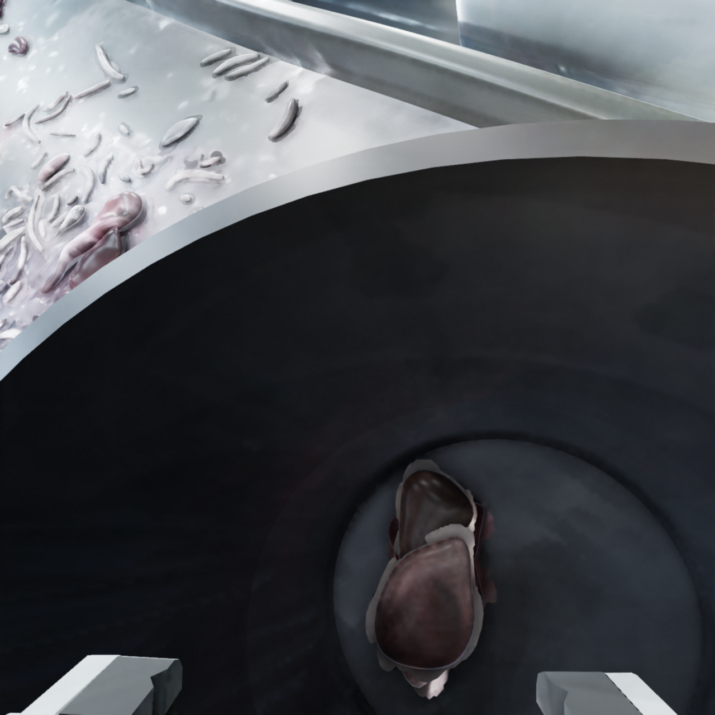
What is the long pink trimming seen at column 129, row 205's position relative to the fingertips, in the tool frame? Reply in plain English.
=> The fingertips will meet the long pink trimming after a gripper-frame move of 0.218 meters left, 0.236 meters up and 0.313 meters forward.
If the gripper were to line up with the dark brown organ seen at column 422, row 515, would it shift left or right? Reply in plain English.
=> With the gripper as reference, the dark brown organ seen at column 422, row 515 sits to the right.
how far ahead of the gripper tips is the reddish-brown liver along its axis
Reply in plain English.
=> Depth-wise, along the approach, the reddish-brown liver lies in front of the fingers by 0.149 meters.
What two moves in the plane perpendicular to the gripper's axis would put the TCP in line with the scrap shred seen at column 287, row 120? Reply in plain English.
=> The sideways and vertical offset from the gripper's axis to the scrap shred seen at column 287, row 120 is 0.068 meters left and 0.302 meters up.
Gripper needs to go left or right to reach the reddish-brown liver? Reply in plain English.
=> Horizontally, the reddish-brown liver is offset from the gripper to the right.
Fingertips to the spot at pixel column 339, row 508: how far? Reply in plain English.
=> Straight-line range from the fingertips to the spot at pixel column 339, row 508: 0.204 meters.
